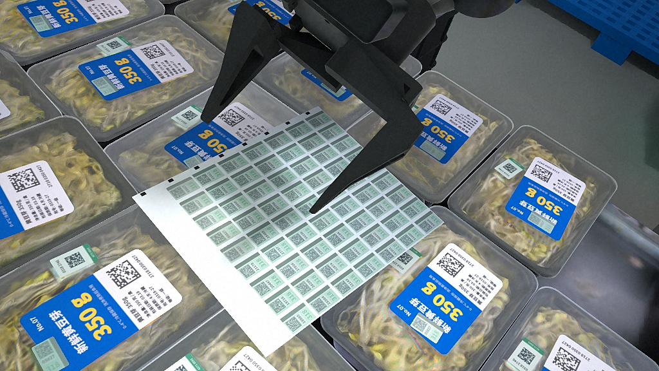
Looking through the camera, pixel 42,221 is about 48.5 cm away.
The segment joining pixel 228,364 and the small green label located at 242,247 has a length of 9.9 cm.
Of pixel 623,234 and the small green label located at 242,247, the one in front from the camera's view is the small green label located at 242,247.
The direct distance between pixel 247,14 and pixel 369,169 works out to 11.9 cm.
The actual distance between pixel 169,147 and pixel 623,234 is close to 50.6 cm.
